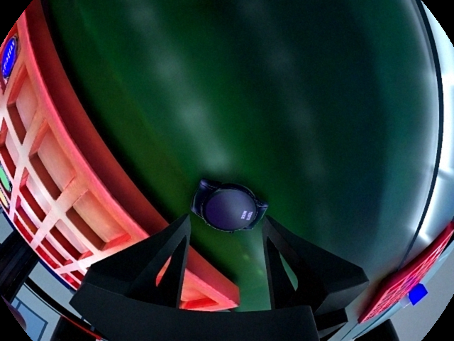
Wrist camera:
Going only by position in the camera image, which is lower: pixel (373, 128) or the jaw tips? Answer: The jaw tips.
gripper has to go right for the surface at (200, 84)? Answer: Nope.
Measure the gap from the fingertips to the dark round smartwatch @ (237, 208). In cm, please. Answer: ~1.4 cm.
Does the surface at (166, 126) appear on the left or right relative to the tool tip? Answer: Left.
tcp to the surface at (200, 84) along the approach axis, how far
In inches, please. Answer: ~0.8 in.
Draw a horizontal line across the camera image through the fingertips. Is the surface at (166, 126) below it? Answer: Nope.
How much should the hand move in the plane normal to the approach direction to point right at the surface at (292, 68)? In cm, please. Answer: 4.1 cm to the right; 9.9 cm up.
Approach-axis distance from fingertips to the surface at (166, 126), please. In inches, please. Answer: ~0.8 in.
